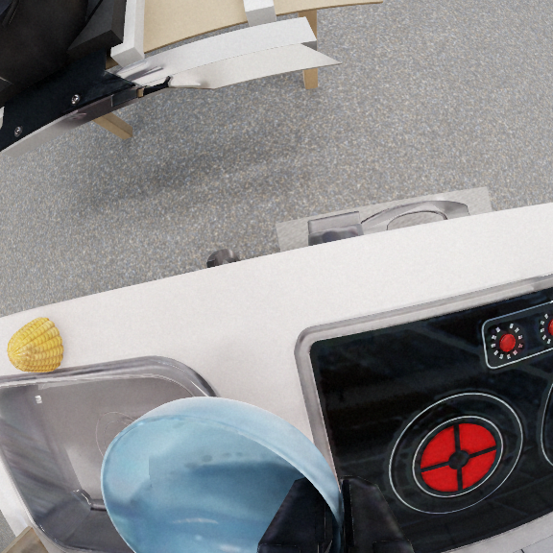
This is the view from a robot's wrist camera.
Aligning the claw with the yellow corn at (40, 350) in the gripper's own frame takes 195 mm left and 20 mm up.
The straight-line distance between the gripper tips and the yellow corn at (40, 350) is 214 mm.
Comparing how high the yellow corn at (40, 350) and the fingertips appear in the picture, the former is higher.
